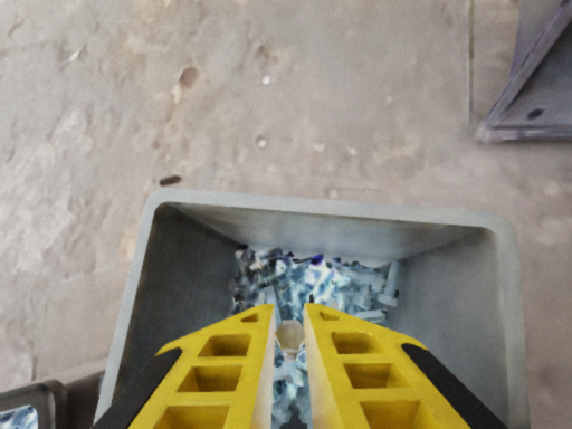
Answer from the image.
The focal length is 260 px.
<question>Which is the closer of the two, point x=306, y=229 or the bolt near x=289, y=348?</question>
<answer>Looks like the bolt near x=289, y=348.</answer>
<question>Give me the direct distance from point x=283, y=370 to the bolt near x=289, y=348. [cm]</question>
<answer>5.6 centimetres</answer>
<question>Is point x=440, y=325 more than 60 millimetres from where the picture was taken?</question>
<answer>Yes.</answer>
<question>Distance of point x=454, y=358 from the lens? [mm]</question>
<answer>95 millimetres from the camera.</answer>
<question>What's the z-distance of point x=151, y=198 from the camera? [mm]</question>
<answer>Approximately 100 millimetres.</answer>
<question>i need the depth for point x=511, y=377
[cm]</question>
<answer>Looks like 7.1 centimetres.</answer>
